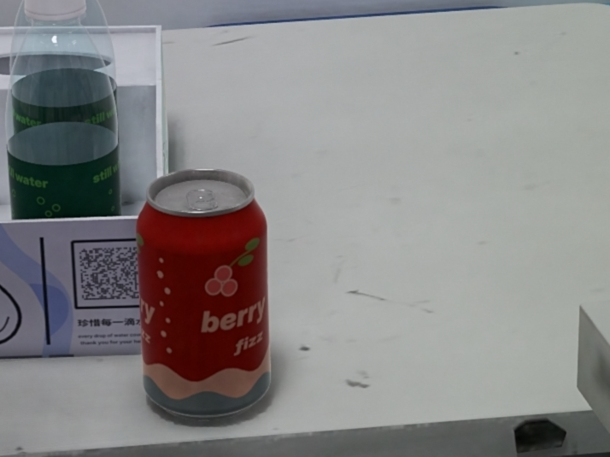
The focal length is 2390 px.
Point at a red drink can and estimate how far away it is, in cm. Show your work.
Position in the image: (203, 213)
Opposite edges: (200, 168), (206, 421)
Span in pixels = sqrt((206 - 200)^2 + (421 - 168)^2) = 253 px
Physical span ≈ 12.7 cm
Depth = focal length * physical span / span in pixels = 2390 * 12.7 / 253 = 120.0 cm
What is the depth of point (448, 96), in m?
1.61
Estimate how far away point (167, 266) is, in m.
1.17
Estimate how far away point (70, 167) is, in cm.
127.0
